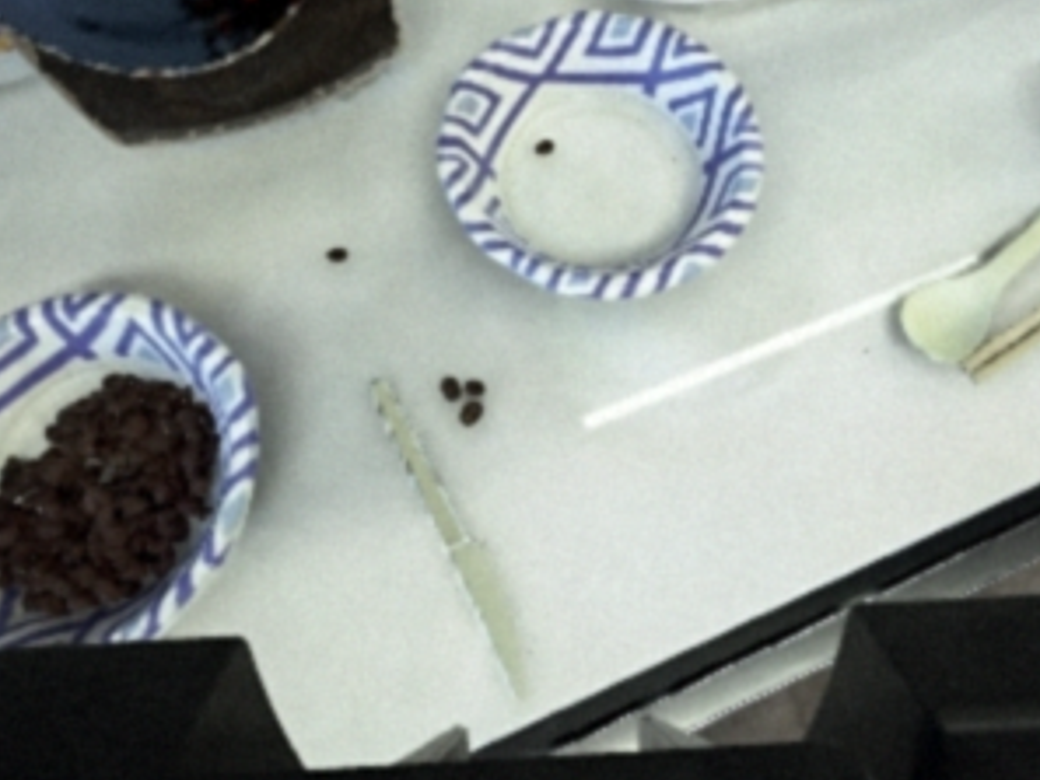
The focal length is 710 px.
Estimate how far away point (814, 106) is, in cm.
37.9
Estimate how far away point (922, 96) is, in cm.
38.1
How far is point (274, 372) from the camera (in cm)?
33.2
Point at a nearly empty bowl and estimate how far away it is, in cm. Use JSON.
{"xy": [656, 96], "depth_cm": 36.8}
